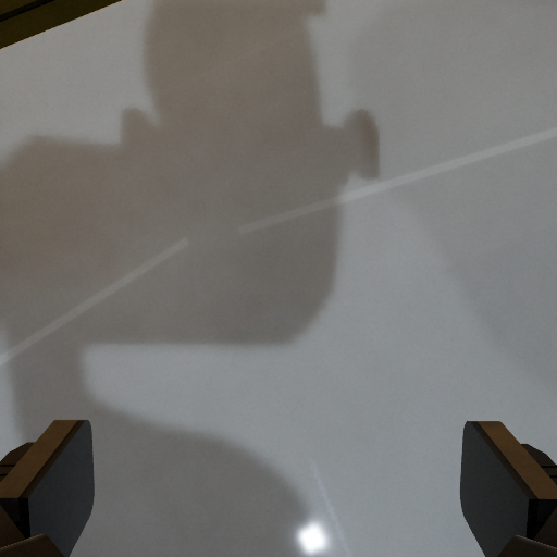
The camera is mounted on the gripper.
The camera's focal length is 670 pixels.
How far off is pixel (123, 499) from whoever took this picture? 41.7 centimeters from the camera.
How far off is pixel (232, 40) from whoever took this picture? 42.7 centimeters from the camera.
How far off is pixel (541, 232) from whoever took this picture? 42.2 centimeters from the camera.
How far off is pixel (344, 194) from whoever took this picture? 42.3 centimeters from the camera.
